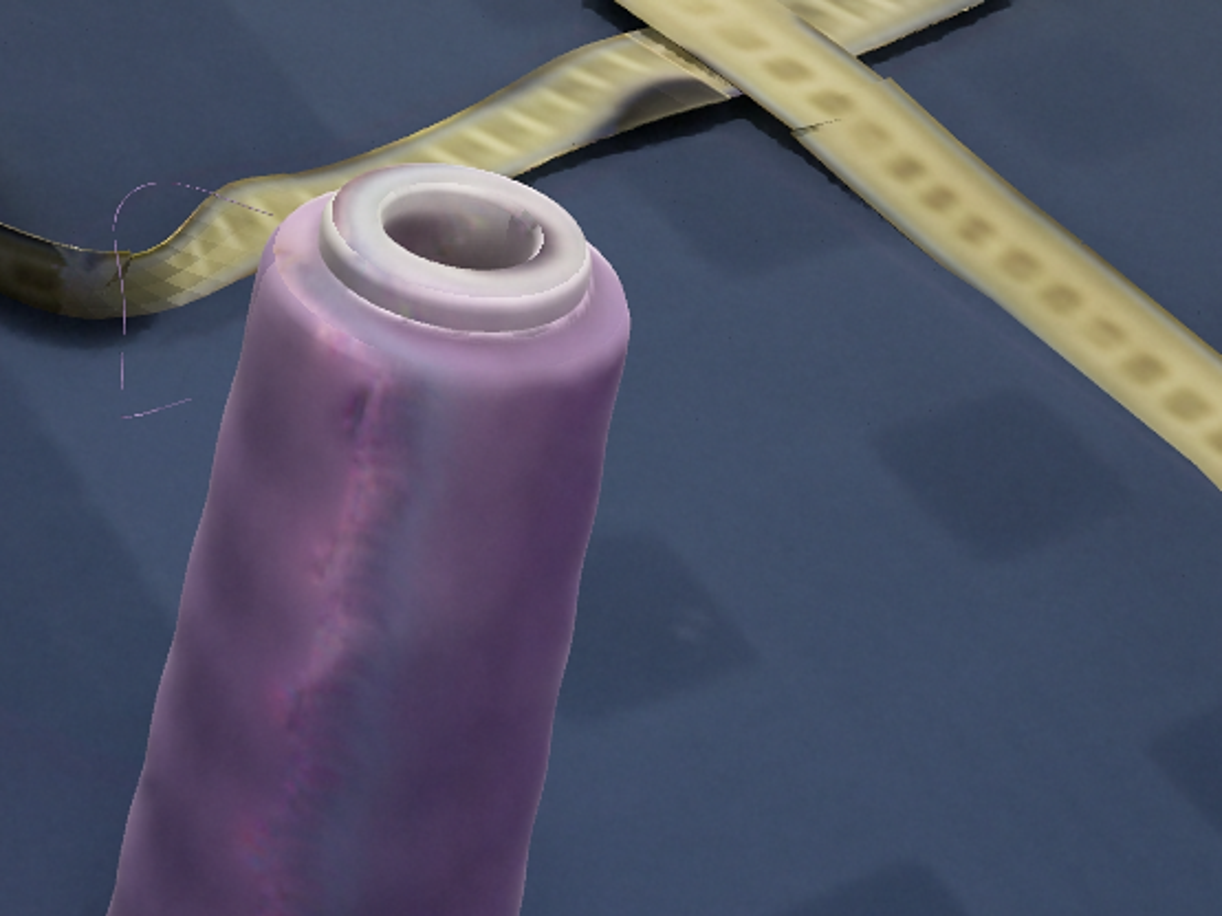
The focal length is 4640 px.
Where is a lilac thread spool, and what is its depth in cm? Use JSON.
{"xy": [384, 721], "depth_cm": 50.2}
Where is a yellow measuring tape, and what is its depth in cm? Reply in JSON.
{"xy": [1165, 390], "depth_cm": 70.4}
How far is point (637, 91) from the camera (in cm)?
75.1
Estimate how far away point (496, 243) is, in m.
0.50
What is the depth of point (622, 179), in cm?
73.4
